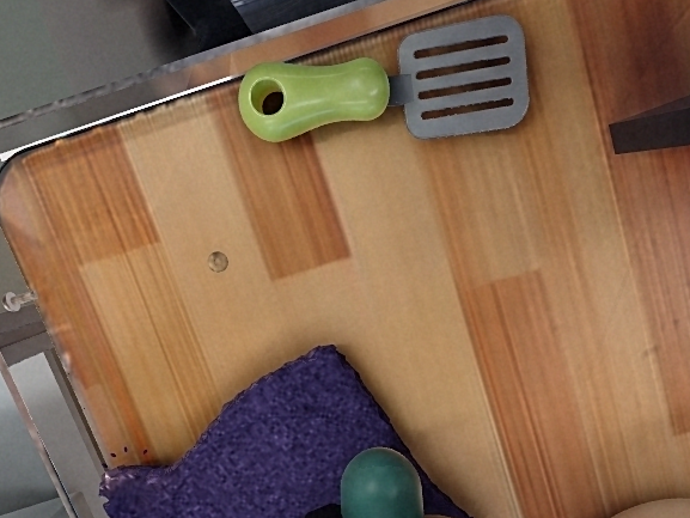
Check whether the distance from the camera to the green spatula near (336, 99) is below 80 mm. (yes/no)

no

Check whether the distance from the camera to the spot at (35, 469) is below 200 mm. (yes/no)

no

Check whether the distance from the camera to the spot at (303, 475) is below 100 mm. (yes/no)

no

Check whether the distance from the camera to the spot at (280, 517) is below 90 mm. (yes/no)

no

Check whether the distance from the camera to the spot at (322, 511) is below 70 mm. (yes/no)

no

